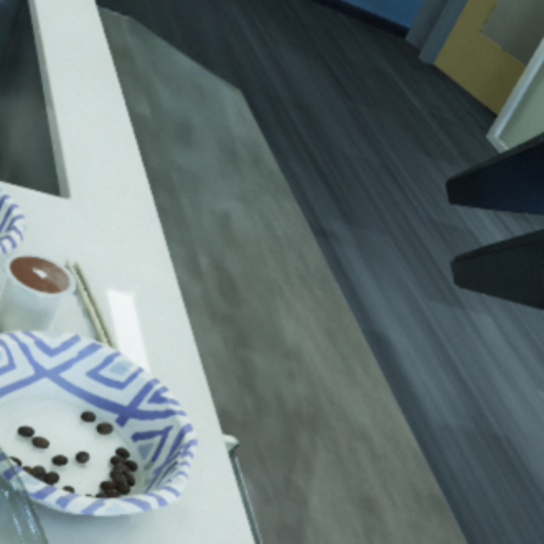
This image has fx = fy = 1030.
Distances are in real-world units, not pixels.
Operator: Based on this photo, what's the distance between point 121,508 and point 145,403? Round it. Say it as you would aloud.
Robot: Eleven centimetres.
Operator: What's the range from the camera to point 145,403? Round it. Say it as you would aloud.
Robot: Sixty-seven centimetres.
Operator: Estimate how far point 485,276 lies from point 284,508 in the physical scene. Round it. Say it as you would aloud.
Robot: One hundred seventy-six centimetres.
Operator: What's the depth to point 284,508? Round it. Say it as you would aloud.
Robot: Two hundred seven centimetres.
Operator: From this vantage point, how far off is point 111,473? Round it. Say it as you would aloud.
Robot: Sixty-three centimetres.
